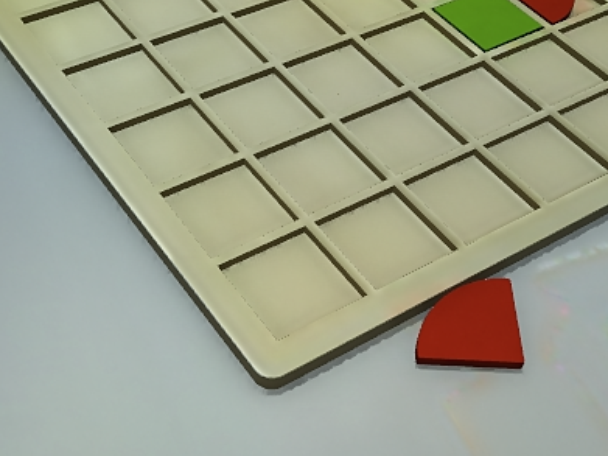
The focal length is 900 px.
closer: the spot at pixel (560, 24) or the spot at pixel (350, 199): the spot at pixel (350, 199)
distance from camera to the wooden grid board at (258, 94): 0.270 m
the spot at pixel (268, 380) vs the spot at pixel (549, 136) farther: the spot at pixel (549, 136)
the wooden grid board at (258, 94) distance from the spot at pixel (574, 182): 0.095 m
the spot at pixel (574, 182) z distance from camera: 0.254 m
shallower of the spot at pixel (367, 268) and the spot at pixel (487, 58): the spot at pixel (367, 268)
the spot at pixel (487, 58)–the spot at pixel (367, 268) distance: 0.094 m
